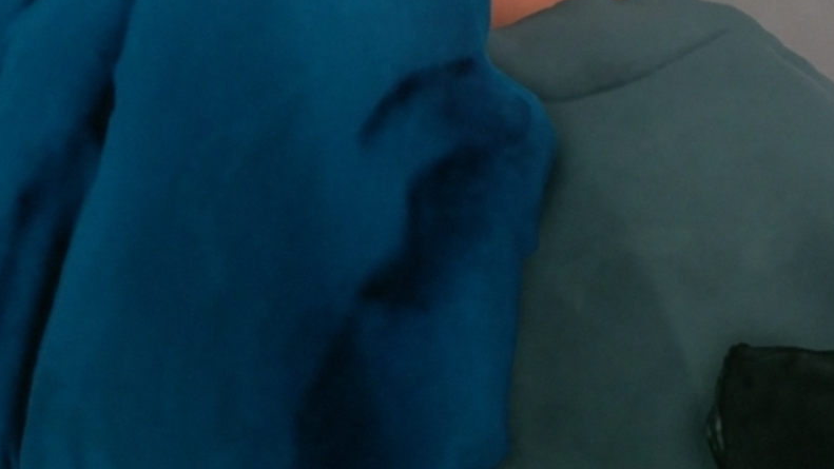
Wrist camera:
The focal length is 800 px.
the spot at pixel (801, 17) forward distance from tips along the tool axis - 8 inches.
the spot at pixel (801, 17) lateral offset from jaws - 6 inches to the right.
